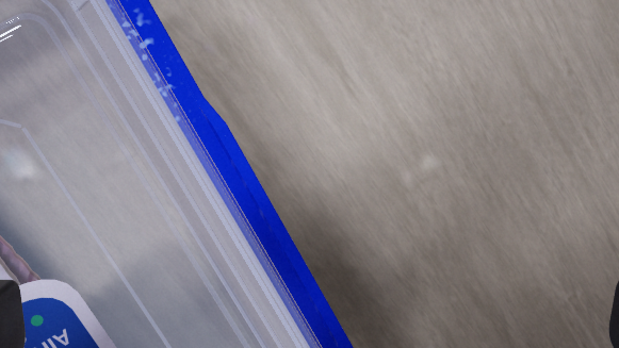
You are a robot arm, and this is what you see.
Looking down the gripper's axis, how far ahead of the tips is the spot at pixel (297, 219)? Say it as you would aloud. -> fifteen centimetres
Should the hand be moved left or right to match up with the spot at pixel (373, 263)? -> right
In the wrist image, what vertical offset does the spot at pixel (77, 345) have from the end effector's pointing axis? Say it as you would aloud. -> down: four centimetres
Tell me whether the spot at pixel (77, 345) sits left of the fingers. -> yes
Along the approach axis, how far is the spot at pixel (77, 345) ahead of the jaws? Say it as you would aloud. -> six centimetres
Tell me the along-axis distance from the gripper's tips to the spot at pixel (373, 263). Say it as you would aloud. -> sixteen centimetres
